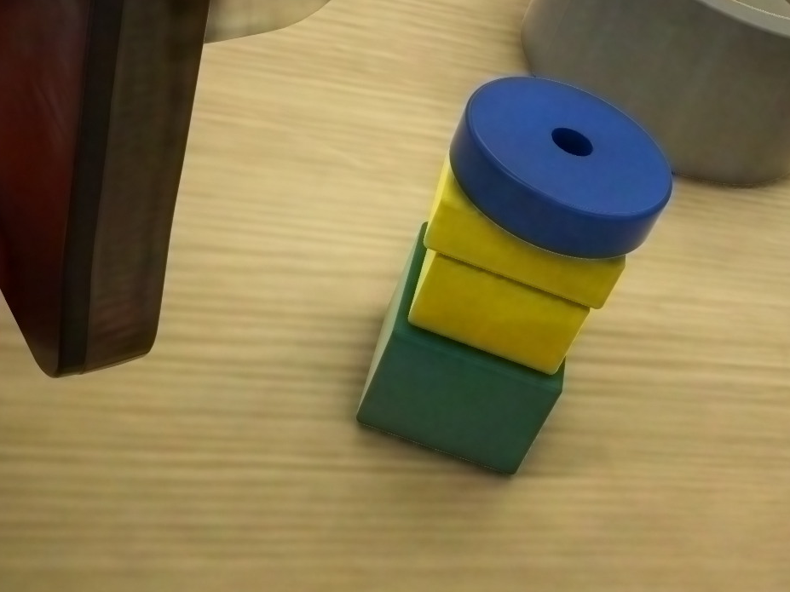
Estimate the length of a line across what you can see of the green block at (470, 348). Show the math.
True size ~ 3.6 cm
Edge pixels: (384, 319), (563, 380)
Size in the image = sqrt((563 - 384)**2 + (380 - 319)**2) = 189 px
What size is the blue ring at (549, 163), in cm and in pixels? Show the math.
True size ~ 3.6 cm
Edge pixels: (460, 119), (658, 218)
Size in the image = sqrt((658 - 460)**2 + (218 - 119)**2) = 221 px
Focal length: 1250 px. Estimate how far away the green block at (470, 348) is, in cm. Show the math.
Depth = focal length * true size / size in the image = 1250 * 3.6 / 189 = 23.8 cm
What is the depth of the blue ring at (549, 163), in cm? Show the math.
Depth = focal length * true size / size in the image = 1250 * 3.6 / 221 = 20.4 cm
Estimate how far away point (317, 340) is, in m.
0.242
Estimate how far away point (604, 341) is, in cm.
27.4
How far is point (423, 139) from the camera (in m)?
0.307
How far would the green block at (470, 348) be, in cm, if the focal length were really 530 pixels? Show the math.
Depth = focal length * true size / size in the image = 530 * 3.6 / 189 = 10.1 cm
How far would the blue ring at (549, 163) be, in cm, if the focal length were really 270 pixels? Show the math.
Depth = focal length * true size / size in the image = 270 * 3.6 / 221 = 4.4 cm
